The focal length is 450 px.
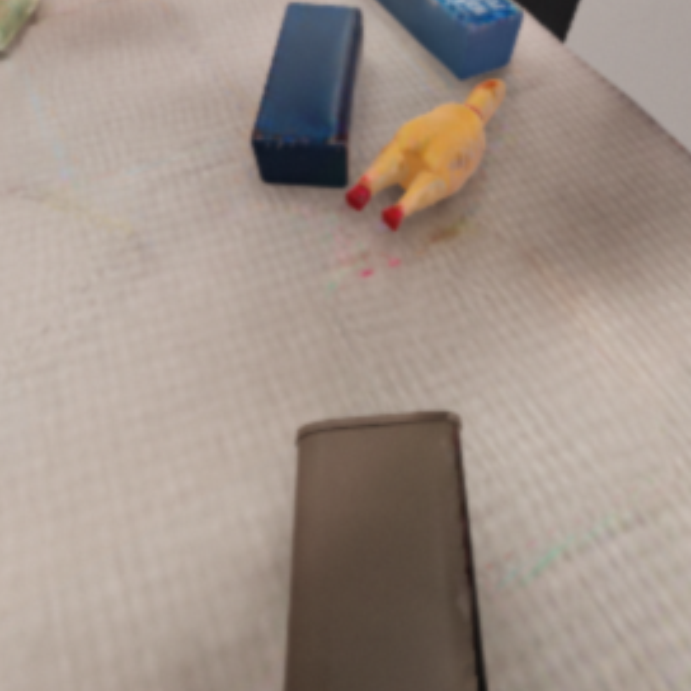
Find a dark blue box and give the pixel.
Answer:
(321,113)

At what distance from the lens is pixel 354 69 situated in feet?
1.042

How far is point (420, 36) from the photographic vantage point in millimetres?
385

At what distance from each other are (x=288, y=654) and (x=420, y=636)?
32 mm

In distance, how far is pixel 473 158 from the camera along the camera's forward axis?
278 mm

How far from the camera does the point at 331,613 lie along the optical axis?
0.104 m

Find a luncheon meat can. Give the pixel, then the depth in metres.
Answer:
(389,613), 0.103 metres

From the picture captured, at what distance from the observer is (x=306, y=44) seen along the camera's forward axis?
0.330m

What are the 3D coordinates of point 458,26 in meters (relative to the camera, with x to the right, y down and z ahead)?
(0.087, -0.229, 0.342)

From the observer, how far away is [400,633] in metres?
0.101

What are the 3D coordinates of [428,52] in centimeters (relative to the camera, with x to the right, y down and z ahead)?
(7.3, -23.7, 38.6)

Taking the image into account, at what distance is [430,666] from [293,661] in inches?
1.27

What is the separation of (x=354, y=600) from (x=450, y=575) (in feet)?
0.081

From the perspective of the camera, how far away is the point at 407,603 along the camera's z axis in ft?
0.342

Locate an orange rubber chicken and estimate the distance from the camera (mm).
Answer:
(443, 153), 266 mm

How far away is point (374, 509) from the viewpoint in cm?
11.6
